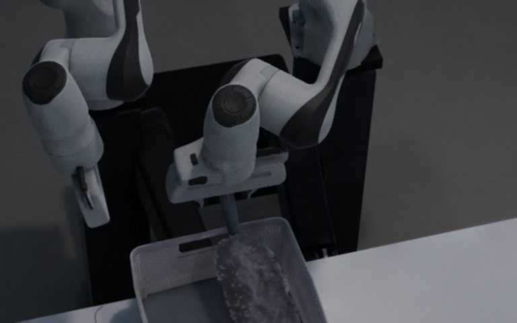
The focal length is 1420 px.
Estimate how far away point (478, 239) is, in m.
2.574
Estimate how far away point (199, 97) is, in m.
3.237
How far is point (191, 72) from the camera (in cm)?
329.3
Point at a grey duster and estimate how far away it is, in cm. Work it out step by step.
Position in the image: (242, 280)
Edge pixels: (216, 274), (275, 253)
Apparent size = sqrt((275 - 216)^2 + (274 - 253)^2) = 63 px
Real size: about 10.5 cm
Distance from the camera = focal length * real size / apparent size = 1420 * 10.5 / 63 = 236.7 cm
